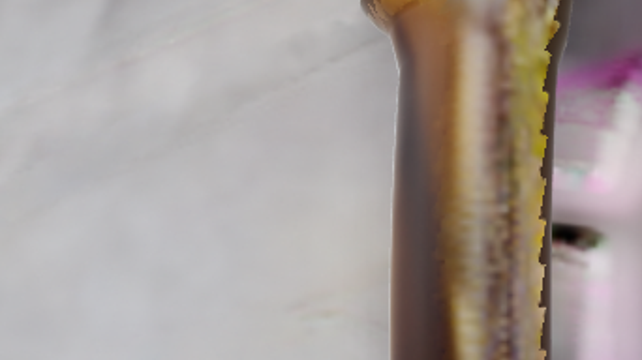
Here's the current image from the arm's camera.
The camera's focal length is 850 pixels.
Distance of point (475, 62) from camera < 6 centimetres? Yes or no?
no

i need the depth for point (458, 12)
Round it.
12 centimetres

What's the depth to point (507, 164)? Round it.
12 centimetres

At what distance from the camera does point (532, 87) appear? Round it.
12 centimetres

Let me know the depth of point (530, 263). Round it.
12 centimetres

